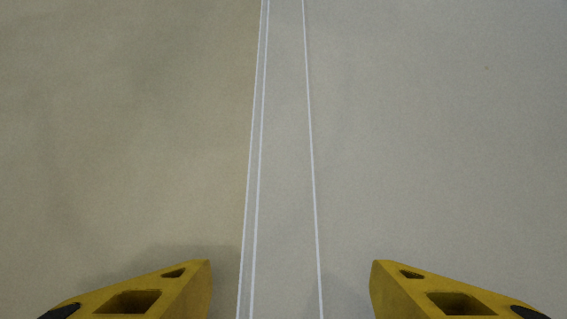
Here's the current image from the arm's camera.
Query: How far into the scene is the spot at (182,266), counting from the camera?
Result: Roughly 8.1 cm from the viewpoint.
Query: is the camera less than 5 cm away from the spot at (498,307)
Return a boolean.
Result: false
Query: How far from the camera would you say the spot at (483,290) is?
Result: About 6.8 cm from the camera.
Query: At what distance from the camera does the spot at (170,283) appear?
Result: 7.1 cm from the camera.
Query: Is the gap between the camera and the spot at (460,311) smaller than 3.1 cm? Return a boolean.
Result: false
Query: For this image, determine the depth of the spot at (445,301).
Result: 6.9 cm or so.
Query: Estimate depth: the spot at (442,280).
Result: Estimated at 7.3 cm.
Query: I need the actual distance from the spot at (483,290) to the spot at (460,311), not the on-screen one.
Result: Around 0.8 cm, point to point.
